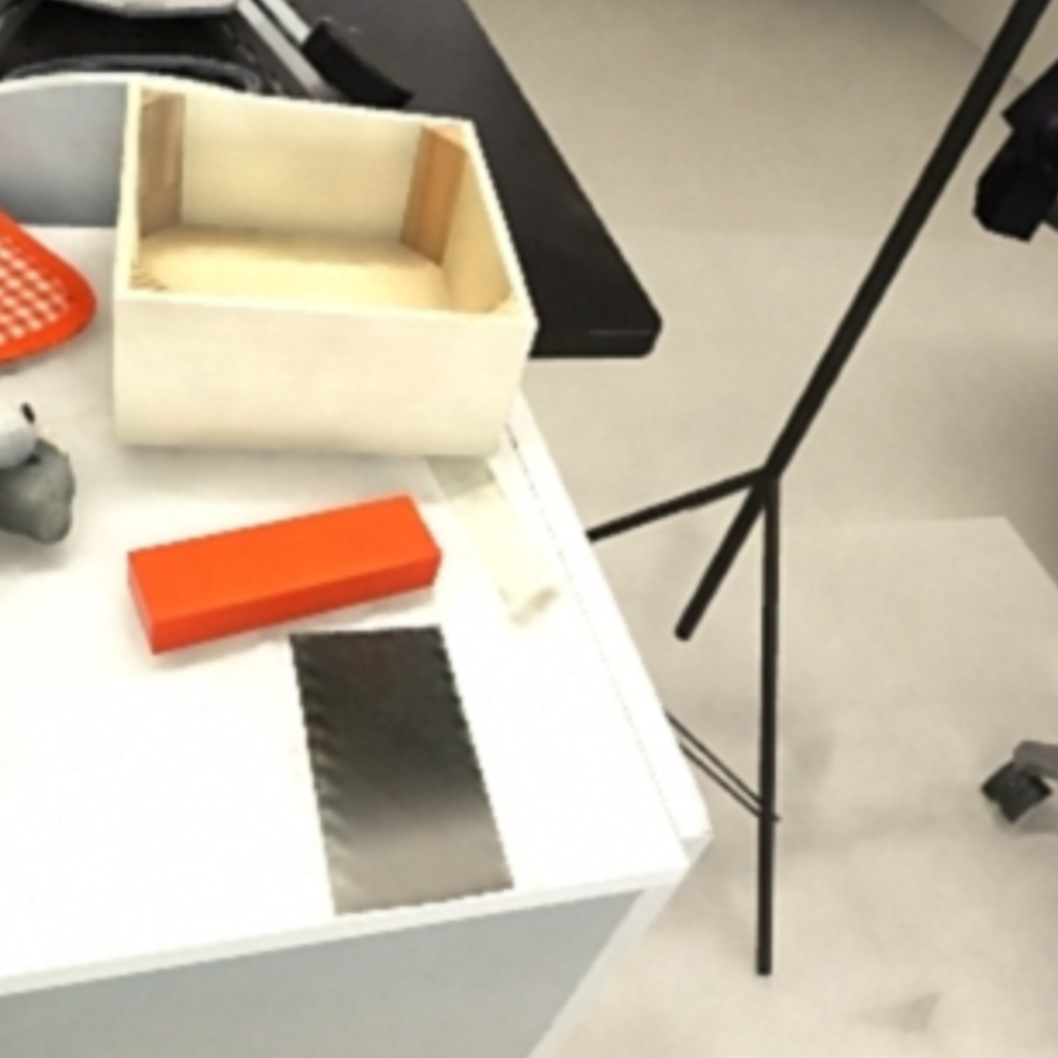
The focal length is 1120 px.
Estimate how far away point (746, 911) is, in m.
1.22
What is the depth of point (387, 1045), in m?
0.39
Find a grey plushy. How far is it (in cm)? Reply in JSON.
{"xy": [36, 491], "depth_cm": 32.2}
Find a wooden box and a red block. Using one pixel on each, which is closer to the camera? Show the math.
Wooden box: pixel (363, 225), depth ≈ 47.6 cm
Red block: pixel (325, 556), depth ≈ 33.9 cm
Compare the depths: 33.9 < 47.6
Answer: red block
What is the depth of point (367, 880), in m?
0.29
